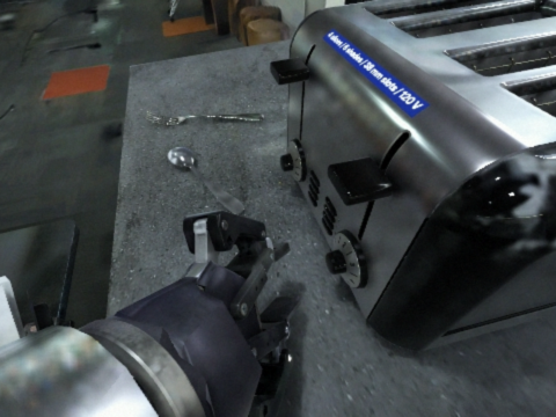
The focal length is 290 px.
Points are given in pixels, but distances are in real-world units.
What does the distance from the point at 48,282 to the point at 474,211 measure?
0.461 metres

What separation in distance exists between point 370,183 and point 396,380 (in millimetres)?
170

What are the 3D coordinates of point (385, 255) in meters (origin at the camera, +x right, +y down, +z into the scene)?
(0.070, 0.031, 0.204)

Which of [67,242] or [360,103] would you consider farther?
[67,242]

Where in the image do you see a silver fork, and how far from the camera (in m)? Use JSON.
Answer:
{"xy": [250, 116], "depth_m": 0.494}

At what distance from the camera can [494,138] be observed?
0.469ft

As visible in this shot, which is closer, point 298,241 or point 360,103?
point 360,103

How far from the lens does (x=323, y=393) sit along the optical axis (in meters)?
0.235

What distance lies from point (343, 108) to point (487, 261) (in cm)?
12.9

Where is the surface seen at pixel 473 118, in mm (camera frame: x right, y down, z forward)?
(94, -44, 153)

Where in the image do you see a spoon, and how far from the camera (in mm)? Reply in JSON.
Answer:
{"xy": [231, 203], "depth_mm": 361}

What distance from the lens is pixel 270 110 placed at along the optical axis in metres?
0.515

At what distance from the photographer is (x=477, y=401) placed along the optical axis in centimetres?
23.6

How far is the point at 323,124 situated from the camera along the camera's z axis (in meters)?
0.254

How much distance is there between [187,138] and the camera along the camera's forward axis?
46.3cm

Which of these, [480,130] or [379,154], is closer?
[480,130]

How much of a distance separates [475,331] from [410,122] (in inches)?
6.79

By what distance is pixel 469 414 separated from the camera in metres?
0.230

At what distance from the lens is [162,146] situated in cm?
44.9
